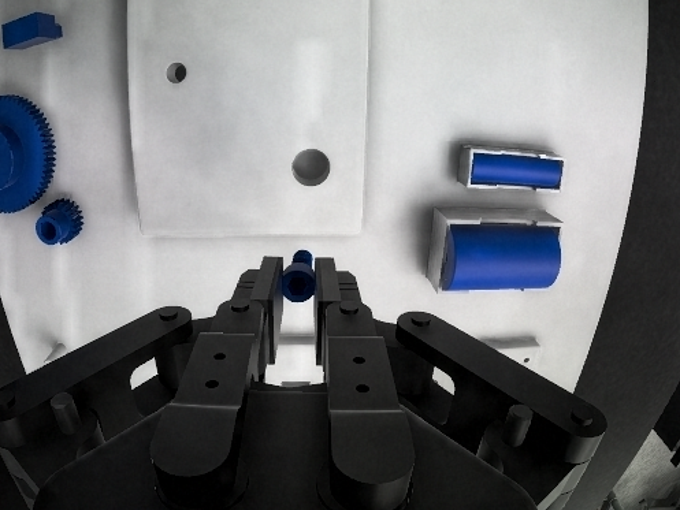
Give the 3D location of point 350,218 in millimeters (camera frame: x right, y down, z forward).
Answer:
(5, -17, 199)

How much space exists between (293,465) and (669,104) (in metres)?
0.288

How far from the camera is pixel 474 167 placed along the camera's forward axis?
0.634 feet

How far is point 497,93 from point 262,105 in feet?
0.371

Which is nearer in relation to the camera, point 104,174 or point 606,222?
point 104,174

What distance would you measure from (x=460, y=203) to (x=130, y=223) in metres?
0.168

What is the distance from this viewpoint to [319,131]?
183 mm

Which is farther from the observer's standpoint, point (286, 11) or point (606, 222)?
point (606, 222)

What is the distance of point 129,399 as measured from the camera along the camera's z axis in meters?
0.089

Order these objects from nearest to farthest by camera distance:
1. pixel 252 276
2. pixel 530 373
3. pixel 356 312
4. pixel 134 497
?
pixel 134 497, pixel 530 373, pixel 356 312, pixel 252 276

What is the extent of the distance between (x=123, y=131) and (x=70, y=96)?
0.116 feet

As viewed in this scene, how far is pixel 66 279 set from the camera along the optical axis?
0.211 meters

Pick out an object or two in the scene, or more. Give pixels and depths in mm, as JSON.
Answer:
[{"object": "thick blue cylinder", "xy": [479, 250], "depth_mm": 192}, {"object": "large blue gear", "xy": [12, 156], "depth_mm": 164}, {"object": "thin blue cylinder", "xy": [486, 172], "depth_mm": 195}, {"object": "small blue gear", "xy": [64, 215], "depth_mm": 187}]

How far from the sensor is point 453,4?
0.582 ft

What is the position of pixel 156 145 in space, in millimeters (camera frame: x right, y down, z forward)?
(-81, -49, 178)

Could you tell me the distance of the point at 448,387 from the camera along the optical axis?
0.818 feet

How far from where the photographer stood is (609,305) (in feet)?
0.845

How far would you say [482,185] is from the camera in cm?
19.9
